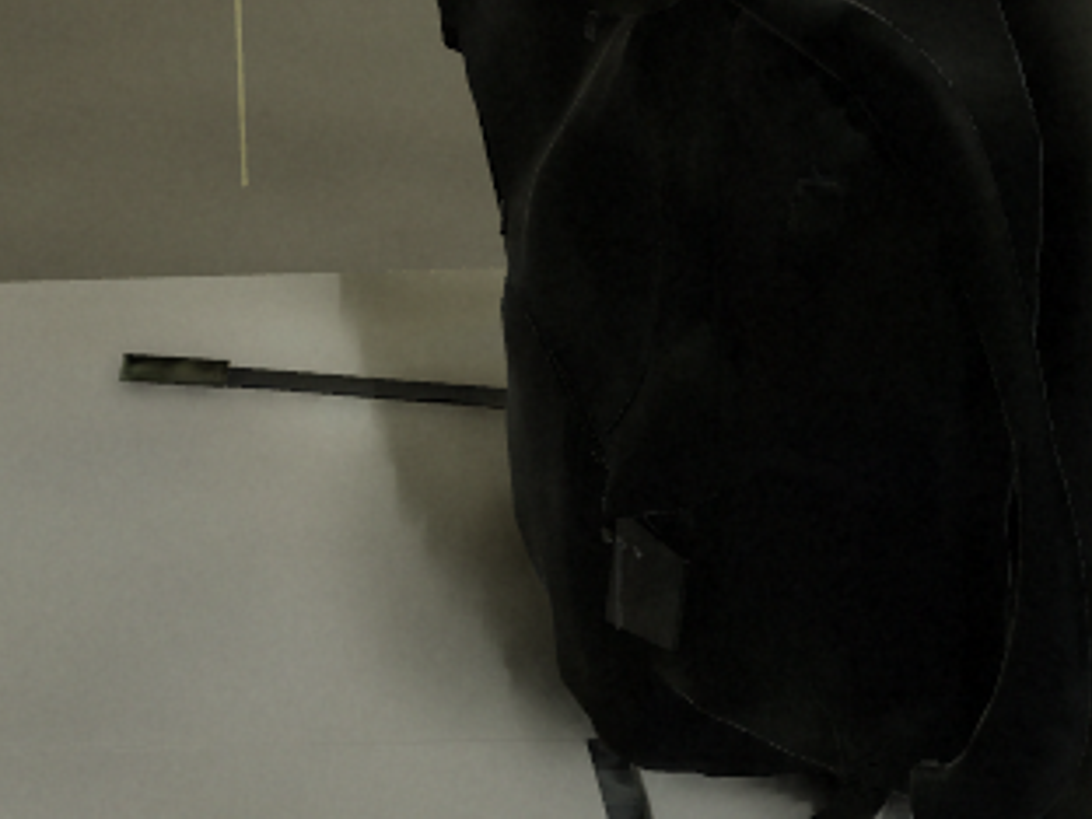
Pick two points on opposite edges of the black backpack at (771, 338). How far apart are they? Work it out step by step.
True span ≈ 33.4 cm
Edges: (553, 627), (1007, 29)
Span in the image = √((1007 - 553)² + (627 - 29)²) = 751 px
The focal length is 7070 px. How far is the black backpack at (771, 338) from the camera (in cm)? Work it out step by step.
Distance = focal length × true span / span in the image = 7070 × 33.4 / 751 = 314.4 cm
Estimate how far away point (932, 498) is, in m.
2.882
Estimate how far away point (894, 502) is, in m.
2.876
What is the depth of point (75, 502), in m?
3.148
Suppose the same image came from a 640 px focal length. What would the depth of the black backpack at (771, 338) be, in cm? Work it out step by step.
Distance = focal length × true span / span in the image = 640 × 33.4 / 751 = 28.5 cm
